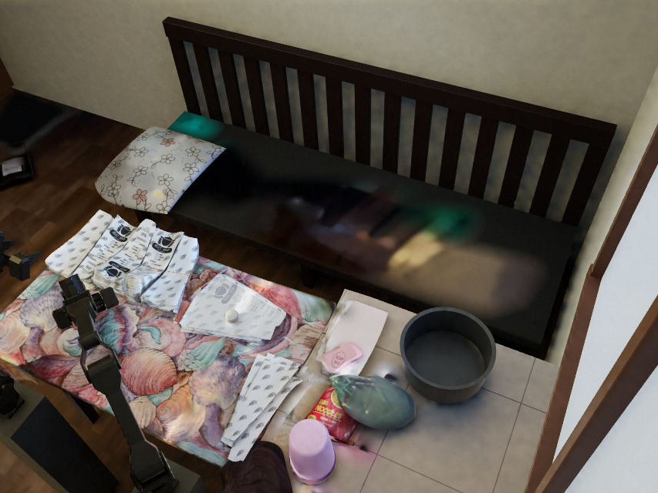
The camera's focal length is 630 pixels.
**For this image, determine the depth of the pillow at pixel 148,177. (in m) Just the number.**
2.79

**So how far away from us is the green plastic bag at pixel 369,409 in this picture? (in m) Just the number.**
1.65

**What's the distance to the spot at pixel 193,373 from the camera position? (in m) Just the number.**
1.83

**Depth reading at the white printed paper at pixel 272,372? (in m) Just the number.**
1.79

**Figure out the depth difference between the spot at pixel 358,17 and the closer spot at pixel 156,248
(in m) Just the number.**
0.37

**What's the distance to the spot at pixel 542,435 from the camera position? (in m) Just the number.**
1.19

